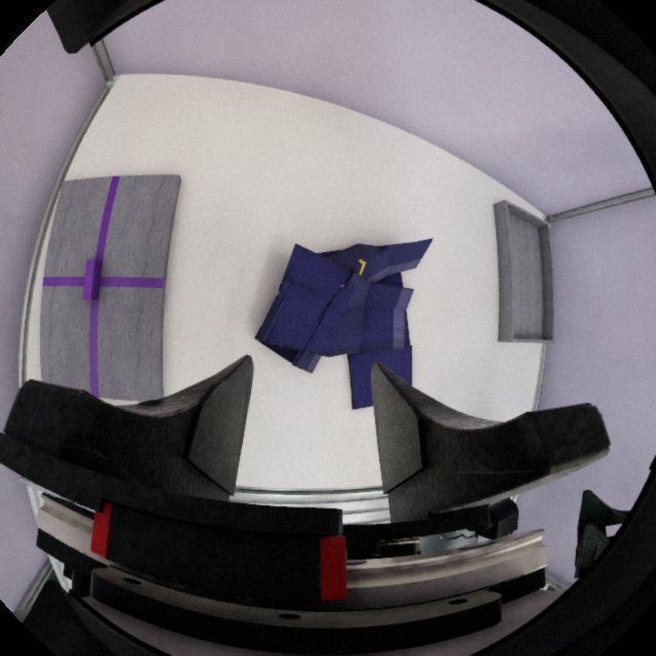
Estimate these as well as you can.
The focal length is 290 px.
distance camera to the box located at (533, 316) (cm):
61.3
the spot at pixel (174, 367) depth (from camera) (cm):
38.2
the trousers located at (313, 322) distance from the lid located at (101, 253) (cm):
32.5
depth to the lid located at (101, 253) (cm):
32.5
